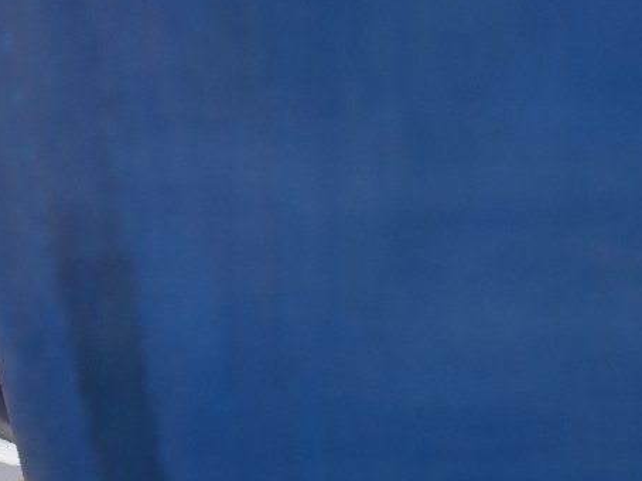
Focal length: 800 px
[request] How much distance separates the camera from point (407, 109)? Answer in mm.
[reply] Roughly 29 mm.
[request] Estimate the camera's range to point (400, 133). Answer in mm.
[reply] Looks like 29 mm.
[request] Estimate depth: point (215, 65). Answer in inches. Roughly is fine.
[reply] 1 in, roughly.
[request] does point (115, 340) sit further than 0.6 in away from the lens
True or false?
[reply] True
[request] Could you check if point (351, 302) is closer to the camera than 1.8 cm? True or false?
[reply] False
